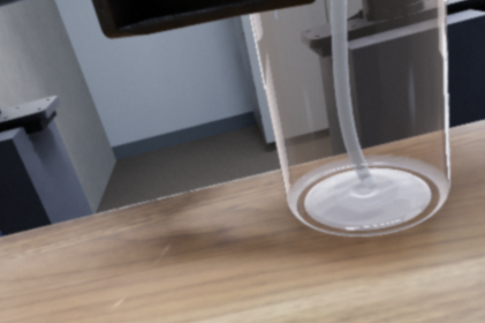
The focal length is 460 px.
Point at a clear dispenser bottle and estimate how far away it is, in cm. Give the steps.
Position in the image: (373, 159)
Endpoints: (261, 73), (448, 69)
Apparent size = sqrt((448 - 261)^2 + (73 - 69)^2) = 187 px
True size ≈ 6.6 cm
Depth = focal length * true size / apparent size = 460 * 6.6 / 187 = 16.2 cm
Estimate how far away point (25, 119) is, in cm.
51.3
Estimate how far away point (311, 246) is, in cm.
19.1
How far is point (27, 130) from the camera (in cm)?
52.1
